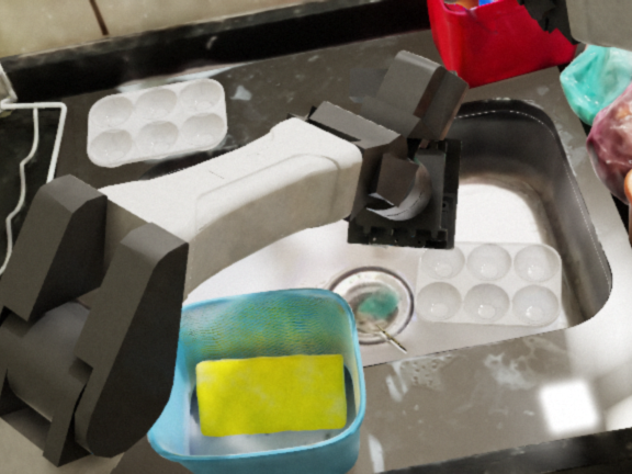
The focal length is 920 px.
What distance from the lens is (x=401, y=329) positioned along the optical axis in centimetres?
99.4

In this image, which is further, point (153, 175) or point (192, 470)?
point (153, 175)

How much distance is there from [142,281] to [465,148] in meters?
0.664

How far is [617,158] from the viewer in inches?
33.11

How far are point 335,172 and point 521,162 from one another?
0.519m

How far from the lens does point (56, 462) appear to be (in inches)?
18.95

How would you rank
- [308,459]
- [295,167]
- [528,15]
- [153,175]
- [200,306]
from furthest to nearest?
[153,175] > [528,15] > [200,306] > [308,459] > [295,167]

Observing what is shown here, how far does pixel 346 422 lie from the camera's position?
75.2 cm

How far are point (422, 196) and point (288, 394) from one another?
0.196m

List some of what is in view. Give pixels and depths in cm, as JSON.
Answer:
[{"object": "yellow sponge", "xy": [319, 384], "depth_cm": 75.2}, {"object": "steel sink", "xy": [505, 150], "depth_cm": 106.1}, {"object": "white wire rack", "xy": [11, 91], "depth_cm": 104.4}, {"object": "egg tray", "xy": [485, 288], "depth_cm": 98.3}]

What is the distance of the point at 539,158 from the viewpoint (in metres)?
1.040

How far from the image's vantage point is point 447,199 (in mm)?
815

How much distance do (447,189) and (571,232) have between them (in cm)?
22.9

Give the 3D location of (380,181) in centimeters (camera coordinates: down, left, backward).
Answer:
(-3.8, -4.4, -63.6)

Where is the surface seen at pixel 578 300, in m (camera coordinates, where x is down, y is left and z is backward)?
(0.066, -0.276, -0.962)

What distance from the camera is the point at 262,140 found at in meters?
0.597

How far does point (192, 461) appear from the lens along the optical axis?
2.183 ft

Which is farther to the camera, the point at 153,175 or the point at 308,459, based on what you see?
the point at 153,175
